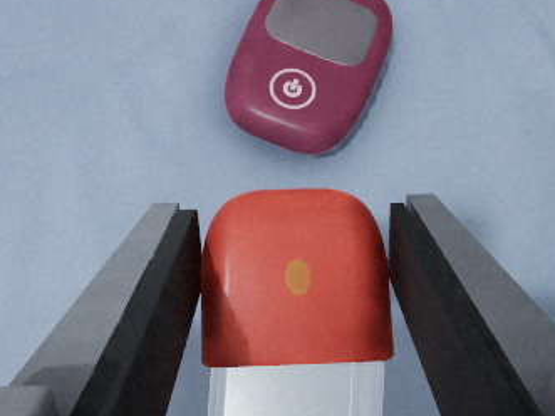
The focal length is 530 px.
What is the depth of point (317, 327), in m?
0.07
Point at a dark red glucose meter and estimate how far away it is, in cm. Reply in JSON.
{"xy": [309, 86], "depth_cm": 19.4}
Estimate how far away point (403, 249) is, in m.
0.07
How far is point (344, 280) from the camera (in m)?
0.08
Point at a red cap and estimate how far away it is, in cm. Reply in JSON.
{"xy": [290, 267], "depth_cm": 7.5}
